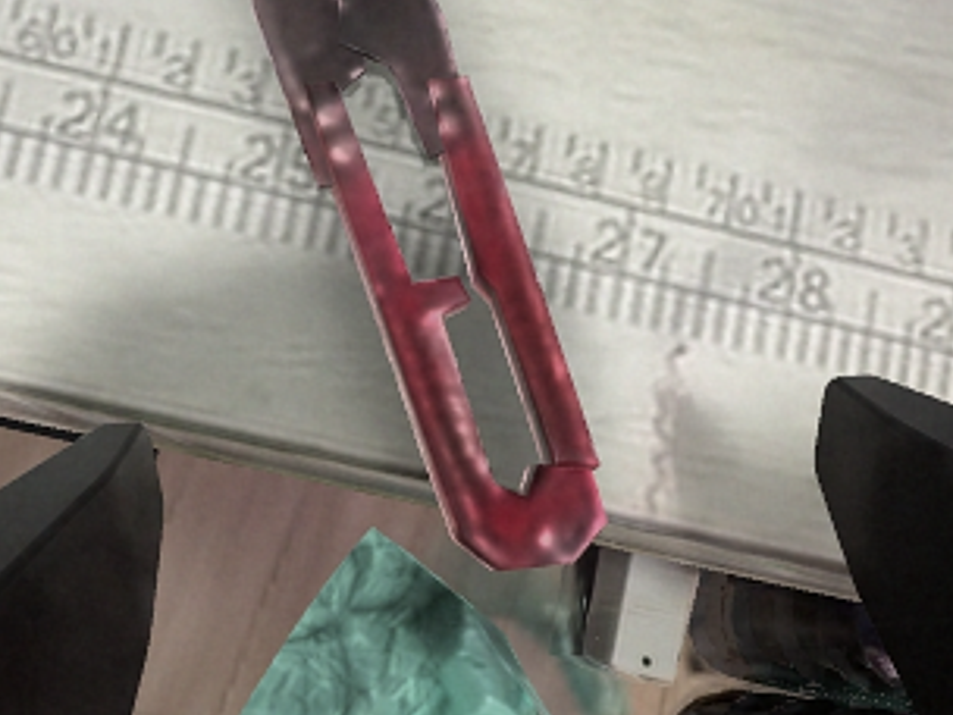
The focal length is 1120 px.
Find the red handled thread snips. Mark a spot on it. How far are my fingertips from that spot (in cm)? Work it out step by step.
Where the fingertips would meet: pixel (488, 450), depth ≈ 11.1 cm
Red handled thread snips: pixel (308, 42), depth ≈ 15.6 cm
Forward = object depth - fingertip depth = 15.6 - 11.1 = 4.5 cm
Right of the fingertips ≈ -2.3 cm
Down from the fingertips ≈ -5.8 cm
Straight-line distance = sqrt(forward^2 + right^2 + down^2) = sqrt(4.5^2 + (-2.3)^2 + (-5.8)^2) = 7.7 cm
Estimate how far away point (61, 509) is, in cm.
8.5
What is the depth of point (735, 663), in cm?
92.3
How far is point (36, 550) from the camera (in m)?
0.079
